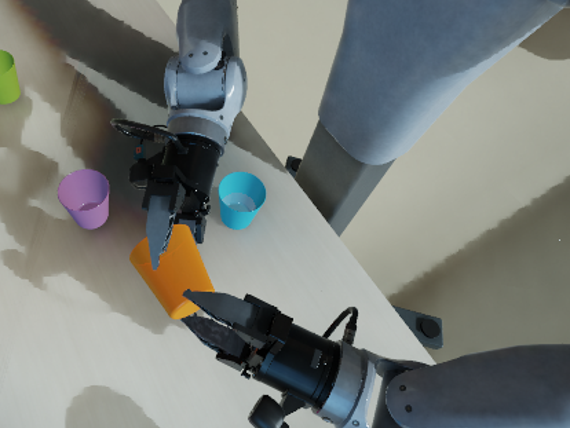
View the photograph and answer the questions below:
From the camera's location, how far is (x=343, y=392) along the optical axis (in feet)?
1.407

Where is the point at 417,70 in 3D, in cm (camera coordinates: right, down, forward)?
(14.8, -16.8, 51.5)

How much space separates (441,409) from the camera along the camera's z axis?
0.418 meters

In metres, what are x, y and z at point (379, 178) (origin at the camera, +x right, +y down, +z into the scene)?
(0.160, -0.068, 0.802)

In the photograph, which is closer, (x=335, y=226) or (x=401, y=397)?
(x=401, y=397)

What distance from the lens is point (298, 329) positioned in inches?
17.87

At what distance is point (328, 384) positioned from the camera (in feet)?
1.418

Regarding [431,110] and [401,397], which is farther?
[431,110]

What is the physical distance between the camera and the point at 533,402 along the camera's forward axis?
0.405m

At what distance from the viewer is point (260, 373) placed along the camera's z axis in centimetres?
43.2

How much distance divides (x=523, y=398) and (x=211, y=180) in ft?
1.159

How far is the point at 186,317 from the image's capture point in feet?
1.605

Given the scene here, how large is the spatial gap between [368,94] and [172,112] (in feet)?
0.872

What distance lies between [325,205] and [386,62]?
341mm

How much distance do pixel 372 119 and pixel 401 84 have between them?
7.6 centimetres

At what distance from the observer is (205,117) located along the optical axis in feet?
1.628

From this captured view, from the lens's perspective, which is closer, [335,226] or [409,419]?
[409,419]
